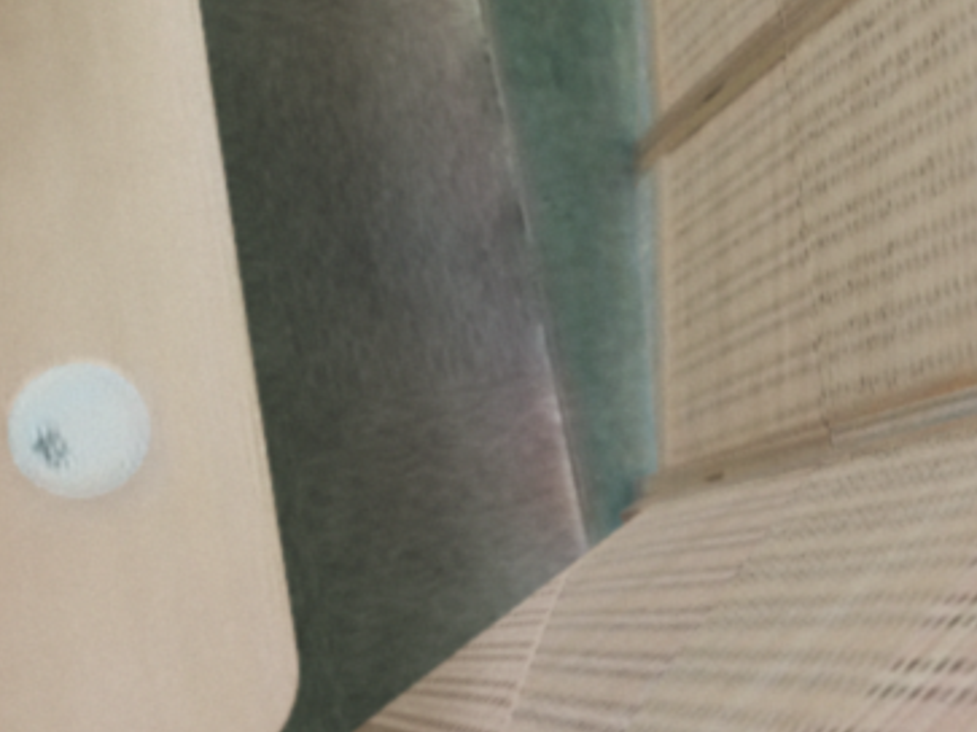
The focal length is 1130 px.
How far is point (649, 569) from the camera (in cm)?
112.6
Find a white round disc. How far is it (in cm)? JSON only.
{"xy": [76, 431], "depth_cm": 60.6}
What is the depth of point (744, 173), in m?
1.333
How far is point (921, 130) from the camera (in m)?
1.046
